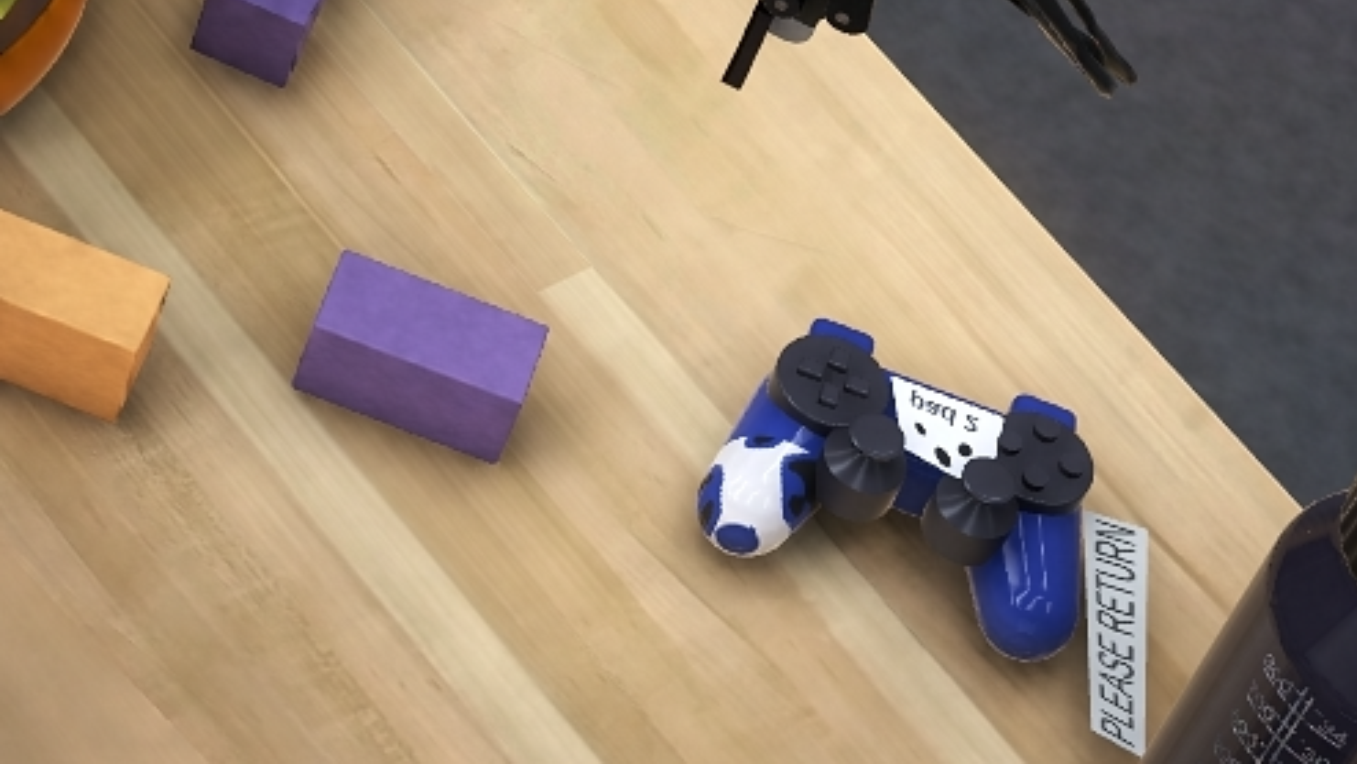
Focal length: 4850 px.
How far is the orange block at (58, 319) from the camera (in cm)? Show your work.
Actual size ≈ 5.2 cm
Edges: (31, 389), (89, 244)
Size in pixels = sqrt((89 - 31)^2 + (389 - 244)^2) = 156 px
Distance = focal length * actual size / size in pixels = 4850 * 5.2 / 156 = 161.7 cm
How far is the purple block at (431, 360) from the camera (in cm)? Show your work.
Actual size ≈ 7.5 cm
Edges: (316, 317), (524, 396)
Size in pixels = sqrt((524 - 316)^2 + (396 - 317)^2) = 222 px
Distance = focal length * actual size / size in pixels = 4850 * 7.5 / 222 = 163.9 cm
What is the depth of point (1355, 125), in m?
3.37
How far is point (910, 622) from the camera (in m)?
1.66
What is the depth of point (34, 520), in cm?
157.8
